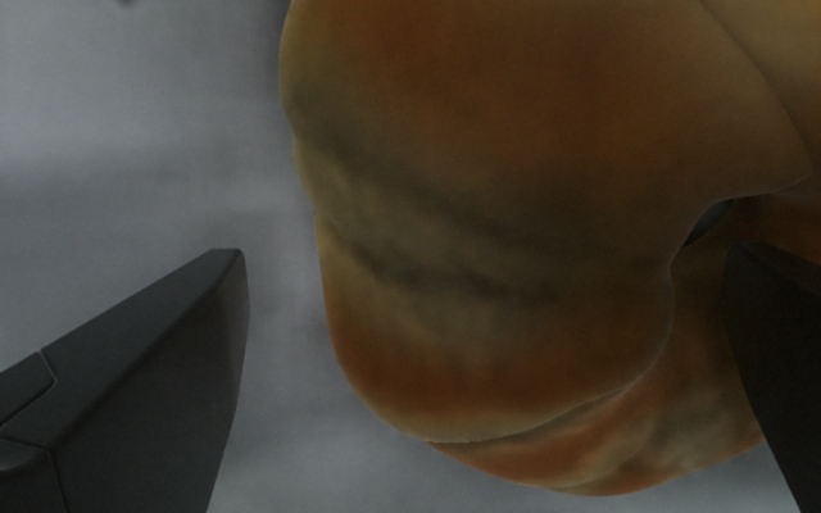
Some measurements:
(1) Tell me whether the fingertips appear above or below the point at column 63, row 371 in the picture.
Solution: above
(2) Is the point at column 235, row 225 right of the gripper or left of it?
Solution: left
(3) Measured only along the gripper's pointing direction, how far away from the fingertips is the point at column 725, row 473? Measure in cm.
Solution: 2.3 centimetres
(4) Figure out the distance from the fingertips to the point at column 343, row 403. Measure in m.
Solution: 0.050 metres
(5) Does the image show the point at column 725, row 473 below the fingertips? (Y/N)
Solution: Y
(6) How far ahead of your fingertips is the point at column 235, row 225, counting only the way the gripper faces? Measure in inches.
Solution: 0.9 inches
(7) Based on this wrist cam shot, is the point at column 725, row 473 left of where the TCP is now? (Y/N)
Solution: N
